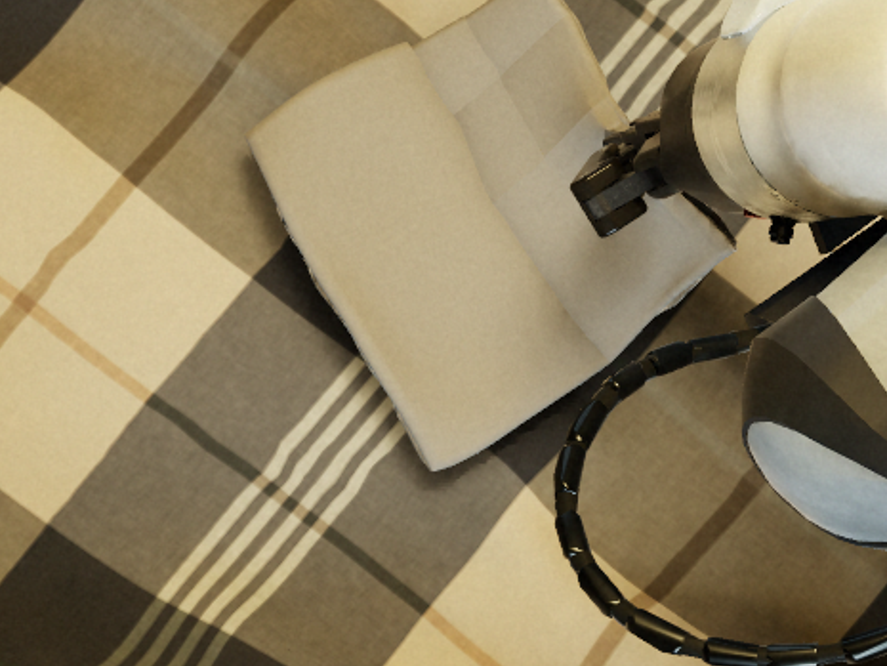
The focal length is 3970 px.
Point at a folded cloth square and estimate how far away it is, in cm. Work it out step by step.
Location: (454, 182)
Endpoints: (380, 51), (594, 373)
Apparent span = sqrt((594 - 380)**2 + (373 - 51)**2) = 387 px
Real span ~ 17.8 cm
Depth = focal length * real span / apparent span = 3970 * 17.8 / 387 = 182.6 cm
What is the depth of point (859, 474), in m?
1.448
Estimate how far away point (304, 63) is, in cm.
185.4
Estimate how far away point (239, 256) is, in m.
1.835
